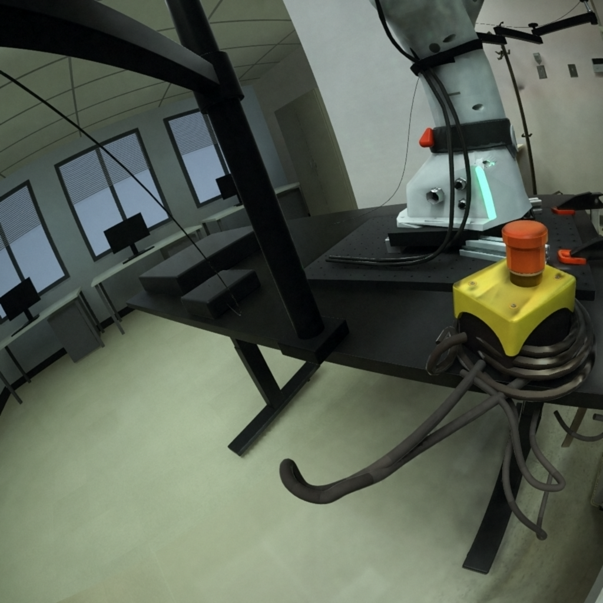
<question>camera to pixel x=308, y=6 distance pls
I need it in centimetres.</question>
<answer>The distance from the camera to pixel x=308, y=6 comes out to 78.4 cm.</answer>
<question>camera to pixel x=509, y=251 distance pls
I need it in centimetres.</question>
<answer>The distance from the camera to pixel x=509, y=251 comes out to 20.1 cm.</answer>
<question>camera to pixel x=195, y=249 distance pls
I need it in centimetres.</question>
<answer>The distance from the camera to pixel x=195, y=249 comes out to 90.7 cm.</answer>
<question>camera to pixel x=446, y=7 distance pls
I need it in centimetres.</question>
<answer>The distance from the camera to pixel x=446, y=7 comes out to 20.9 cm.</answer>
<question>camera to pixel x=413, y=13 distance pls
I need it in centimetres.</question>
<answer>The distance from the camera to pixel x=413, y=13 comes out to 22.3 cm.</answer>
